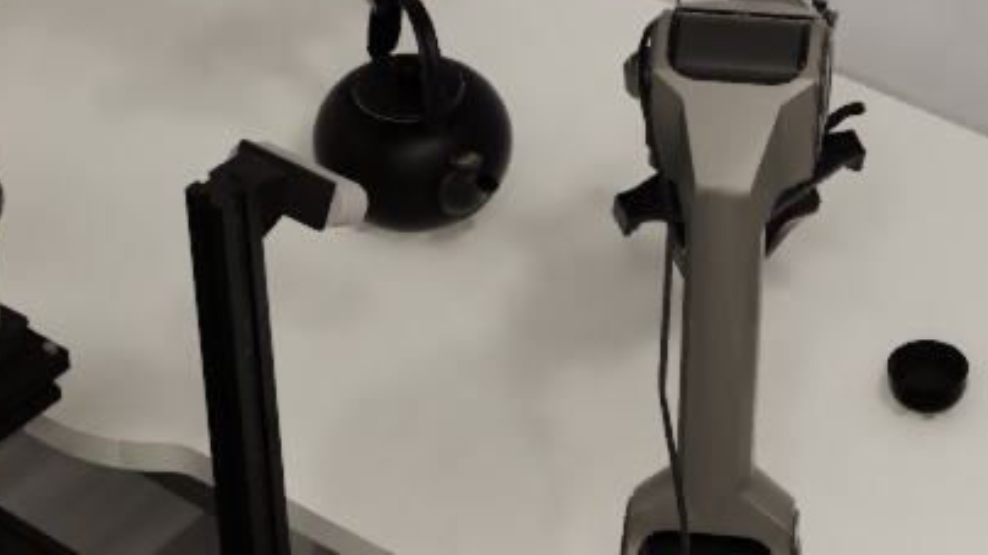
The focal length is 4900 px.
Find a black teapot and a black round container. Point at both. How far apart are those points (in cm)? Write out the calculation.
Black teapot: pixel (421, 157), depth ≈ 324.7 cm
Black round container: pixel (910, 377), depth ≈ 312.1 cm
Offset in the image plane ≈ 33.3 cm
Depth offset = 324.7 - 312.1 = 12.6 cm
Straight-line distance = sqrt(offset in the image plane^2 + depth offset^2) = sqrt(33.3^2 + 12.6^2) = 35.6 cm
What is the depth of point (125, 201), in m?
3.355
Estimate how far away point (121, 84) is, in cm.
346.7
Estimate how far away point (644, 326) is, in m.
3.197
